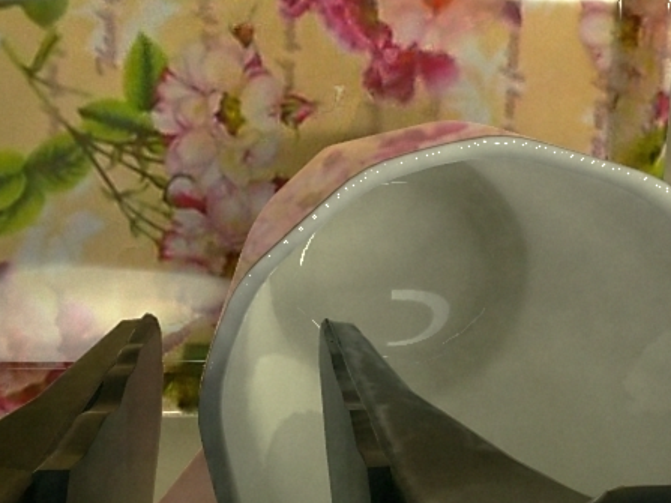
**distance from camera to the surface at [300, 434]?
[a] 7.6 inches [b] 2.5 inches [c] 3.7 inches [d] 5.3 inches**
a

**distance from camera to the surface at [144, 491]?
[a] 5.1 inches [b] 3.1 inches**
a

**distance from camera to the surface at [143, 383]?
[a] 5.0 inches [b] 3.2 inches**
a

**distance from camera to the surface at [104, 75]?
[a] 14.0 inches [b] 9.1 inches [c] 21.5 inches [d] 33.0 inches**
b

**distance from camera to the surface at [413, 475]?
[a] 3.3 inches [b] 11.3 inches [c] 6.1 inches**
a

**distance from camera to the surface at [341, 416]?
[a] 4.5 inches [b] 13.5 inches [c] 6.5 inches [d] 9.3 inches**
a

